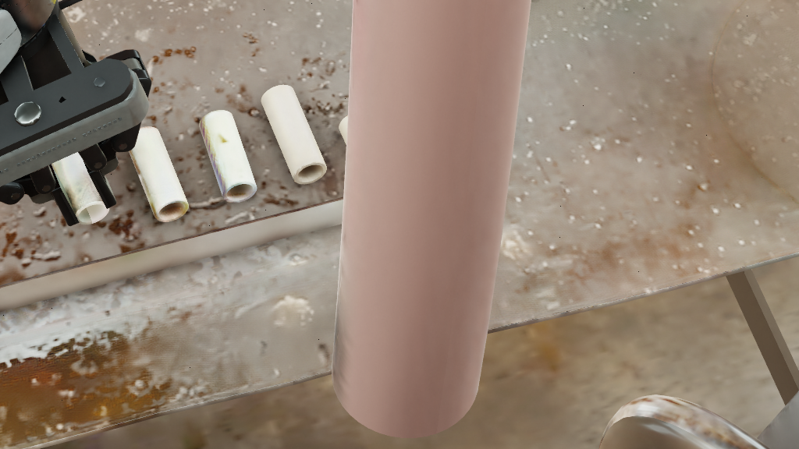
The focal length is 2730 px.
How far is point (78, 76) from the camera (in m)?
1.476
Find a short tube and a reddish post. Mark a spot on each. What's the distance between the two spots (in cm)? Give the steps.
Short tube: at (165, 182), depth ≈ 168.5 cm
Reddish post: at (401, 341), depth ≈ 152.9 cm
Gap across the image ≈ 17.2 cm
Depth gap = 168.5 − 152.9 = 15.6 cm
Distance = √(gap across the image² + depth gap²) = √(17.2² + 15.6²) = 23.2 cm
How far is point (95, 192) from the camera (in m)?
1.646
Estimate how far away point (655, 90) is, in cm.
176.9
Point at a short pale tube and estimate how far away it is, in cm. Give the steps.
Location: (282, 113)
Edges: (273, 87), (313, 181)
Apparent size = √((313 − 273)² + (181 − 87)²) = 102 px
Real size ≈ 6.7 cm
Depth = focal length × real size ÷ apparent size = 2730 × 6.7 ÷ 102 = 179.3 cm
